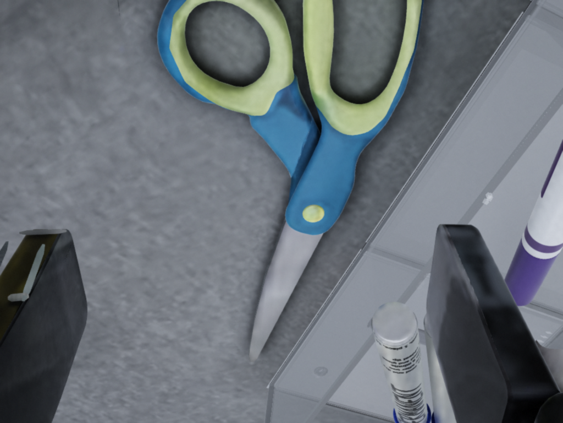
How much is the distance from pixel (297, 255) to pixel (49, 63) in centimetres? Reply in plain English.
The distance is about 12.1 cm.

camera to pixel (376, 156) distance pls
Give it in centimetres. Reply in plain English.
I'd say 23.6 cm.

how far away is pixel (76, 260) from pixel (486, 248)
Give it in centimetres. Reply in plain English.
Straight line: 7.2 cm.

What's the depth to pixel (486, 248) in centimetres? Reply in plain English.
It's roughly 9.9 cm from the lens.

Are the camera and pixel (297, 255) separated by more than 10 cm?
Yes.

